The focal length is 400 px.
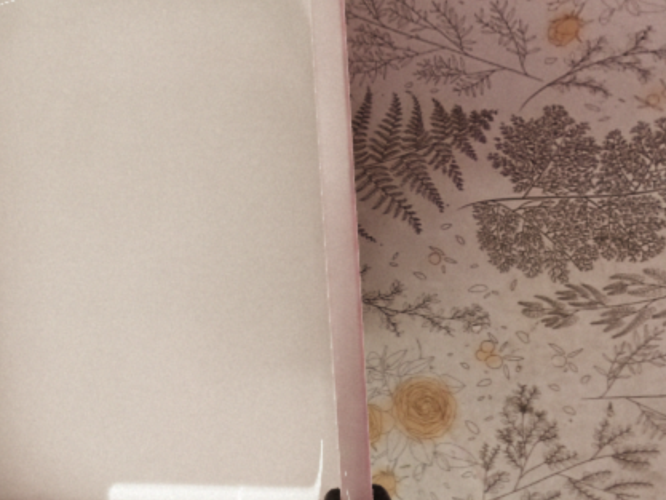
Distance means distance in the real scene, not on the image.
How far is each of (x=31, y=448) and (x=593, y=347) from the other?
0.923 ft

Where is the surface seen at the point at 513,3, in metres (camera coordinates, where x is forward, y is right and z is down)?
(0.260, 0.114, -0.153)

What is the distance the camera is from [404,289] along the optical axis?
0.25 m

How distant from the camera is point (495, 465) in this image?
0.751 feet

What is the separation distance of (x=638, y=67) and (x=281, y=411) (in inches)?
11.07

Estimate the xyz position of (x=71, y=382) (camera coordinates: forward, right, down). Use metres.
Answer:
(0.146, -0.097, 0.051)

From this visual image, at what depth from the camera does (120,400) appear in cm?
14.4

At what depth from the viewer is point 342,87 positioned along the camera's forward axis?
71mm

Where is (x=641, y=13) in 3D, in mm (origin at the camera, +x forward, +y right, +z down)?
(247, 186, -140)

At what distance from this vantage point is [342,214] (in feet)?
0.23

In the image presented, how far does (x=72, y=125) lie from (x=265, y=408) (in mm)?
122

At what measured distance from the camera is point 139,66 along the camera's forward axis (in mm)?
143

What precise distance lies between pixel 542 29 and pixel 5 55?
0.28 meters

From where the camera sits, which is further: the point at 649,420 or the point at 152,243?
the point at 649,420

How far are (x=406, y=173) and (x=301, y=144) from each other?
13.6 centimetres

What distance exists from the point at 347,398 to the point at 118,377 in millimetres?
111

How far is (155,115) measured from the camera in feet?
0.47

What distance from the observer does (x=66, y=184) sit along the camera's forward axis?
0.15m

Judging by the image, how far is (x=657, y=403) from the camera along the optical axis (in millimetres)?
219

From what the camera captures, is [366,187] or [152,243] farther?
[366,187]
